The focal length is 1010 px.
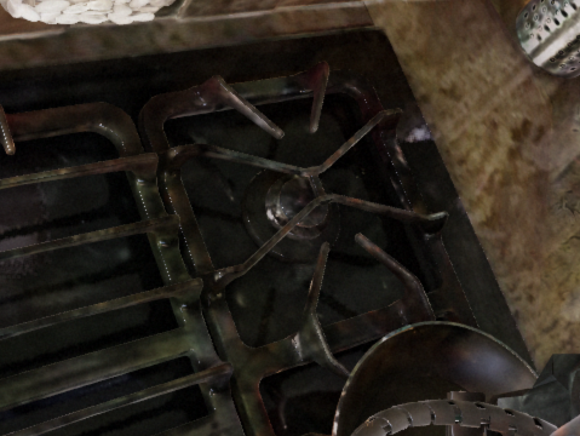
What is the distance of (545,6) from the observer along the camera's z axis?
1.020 metres

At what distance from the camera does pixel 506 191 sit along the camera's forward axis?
96.5cm

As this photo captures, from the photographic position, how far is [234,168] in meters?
0.845

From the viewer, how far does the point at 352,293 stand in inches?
33.25

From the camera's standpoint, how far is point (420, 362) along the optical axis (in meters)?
0.766

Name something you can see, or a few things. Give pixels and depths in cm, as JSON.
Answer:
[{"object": "stove grate", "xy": [316, 85], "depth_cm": 85.6}]

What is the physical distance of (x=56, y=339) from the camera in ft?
2.398

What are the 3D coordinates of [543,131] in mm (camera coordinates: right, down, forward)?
(261, -89, 1020)

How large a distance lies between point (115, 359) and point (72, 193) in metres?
0.139

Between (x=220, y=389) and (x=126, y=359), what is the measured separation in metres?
0.069

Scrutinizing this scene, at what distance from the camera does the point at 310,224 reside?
822mm

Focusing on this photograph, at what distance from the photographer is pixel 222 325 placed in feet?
2.477

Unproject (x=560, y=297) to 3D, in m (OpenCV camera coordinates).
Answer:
(0.254, 0.075, 0.938)
